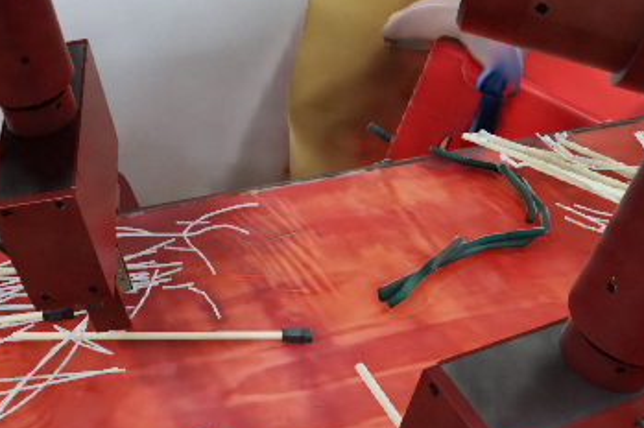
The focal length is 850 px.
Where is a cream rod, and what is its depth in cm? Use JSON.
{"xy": [294, 332], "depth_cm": 58.5}
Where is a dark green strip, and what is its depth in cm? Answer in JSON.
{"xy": [386, 292], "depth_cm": 62.1}
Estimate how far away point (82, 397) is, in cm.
54.1
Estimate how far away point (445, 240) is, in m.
0.677
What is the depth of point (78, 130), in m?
0.430
